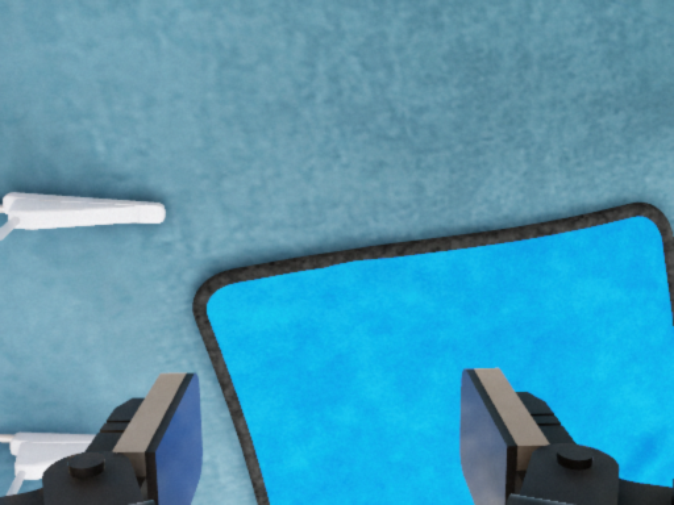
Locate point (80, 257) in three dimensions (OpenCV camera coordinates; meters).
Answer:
(-0.139, 0.003, 0.425)

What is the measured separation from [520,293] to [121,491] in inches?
14.71

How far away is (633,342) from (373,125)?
207 millimetres

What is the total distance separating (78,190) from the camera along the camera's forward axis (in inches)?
16.30

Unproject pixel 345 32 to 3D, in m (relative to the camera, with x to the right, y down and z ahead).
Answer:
(0.004, -0.114, 0.403)

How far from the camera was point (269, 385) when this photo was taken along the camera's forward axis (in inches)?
17.91

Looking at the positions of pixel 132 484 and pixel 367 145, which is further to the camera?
pixel 367 145

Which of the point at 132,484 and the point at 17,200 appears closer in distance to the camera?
the point at 132,484

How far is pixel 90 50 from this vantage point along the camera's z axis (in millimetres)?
393

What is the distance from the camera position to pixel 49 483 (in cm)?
10.6

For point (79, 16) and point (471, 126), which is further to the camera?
point (471, 126)

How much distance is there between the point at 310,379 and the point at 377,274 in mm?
75

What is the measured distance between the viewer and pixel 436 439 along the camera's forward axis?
0.477m

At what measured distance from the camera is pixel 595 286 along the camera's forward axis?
1.494ft

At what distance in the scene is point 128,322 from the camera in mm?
440

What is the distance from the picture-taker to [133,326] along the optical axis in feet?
1.447

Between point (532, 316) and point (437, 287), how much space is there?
0.061 meters
